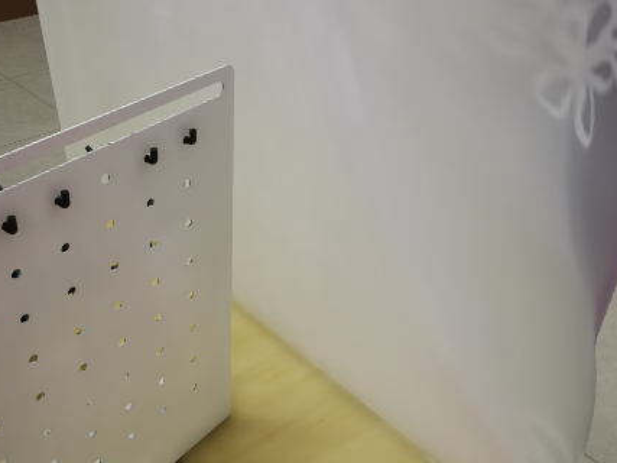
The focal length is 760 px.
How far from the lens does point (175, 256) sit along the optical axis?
0.420 metres

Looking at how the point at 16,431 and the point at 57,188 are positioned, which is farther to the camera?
the point at 16,431

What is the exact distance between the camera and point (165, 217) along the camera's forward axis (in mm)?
400

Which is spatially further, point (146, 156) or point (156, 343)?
point (156, 343)

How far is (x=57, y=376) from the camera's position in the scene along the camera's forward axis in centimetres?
38.2

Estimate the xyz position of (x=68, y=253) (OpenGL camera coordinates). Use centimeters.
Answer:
(-11.1, -1.0, -35.4)

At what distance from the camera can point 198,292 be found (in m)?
0.453

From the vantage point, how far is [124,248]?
384mm

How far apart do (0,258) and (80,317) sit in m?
0.066

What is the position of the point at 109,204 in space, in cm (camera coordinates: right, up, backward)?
(-9.4, 1.3, -36.2)

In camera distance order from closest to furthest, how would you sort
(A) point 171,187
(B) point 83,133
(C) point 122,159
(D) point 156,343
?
(B) point 83,133 → (C) point 122,159 → (A) point 171,187 → (D) point 156,343

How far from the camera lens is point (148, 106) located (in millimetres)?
356

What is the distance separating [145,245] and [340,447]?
0.218 meters

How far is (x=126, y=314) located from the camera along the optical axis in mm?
406

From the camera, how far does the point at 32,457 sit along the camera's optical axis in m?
0.392

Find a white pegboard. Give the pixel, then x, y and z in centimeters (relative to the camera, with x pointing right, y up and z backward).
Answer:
[145, 414], at (-9.8, -11.0, -46.0)

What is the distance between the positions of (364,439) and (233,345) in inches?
5.58

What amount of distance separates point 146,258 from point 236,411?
0.635ft
